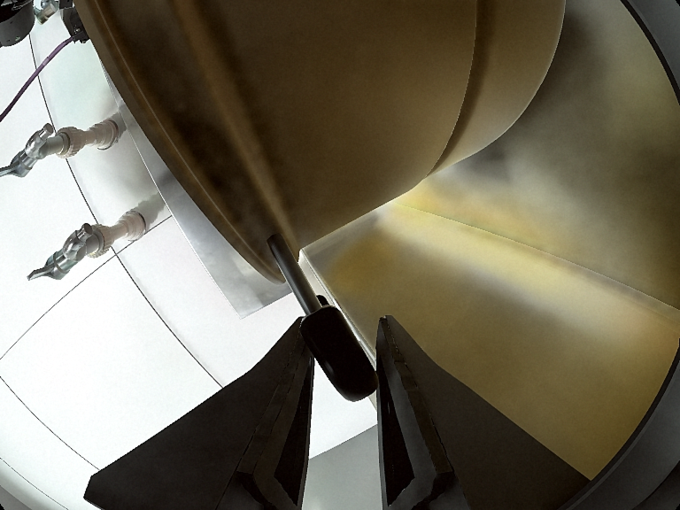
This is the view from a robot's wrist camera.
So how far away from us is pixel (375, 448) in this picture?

0.634 m

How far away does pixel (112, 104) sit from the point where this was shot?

0.320 m

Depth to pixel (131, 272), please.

0.410 m

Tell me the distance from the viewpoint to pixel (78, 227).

0.354 m

